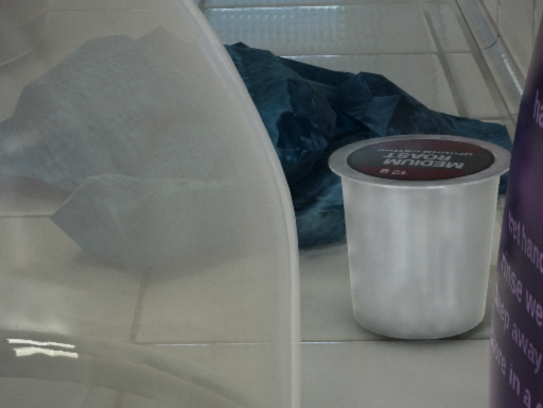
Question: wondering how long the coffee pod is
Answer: 2.3 inches

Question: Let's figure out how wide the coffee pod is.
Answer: 1.5 inches

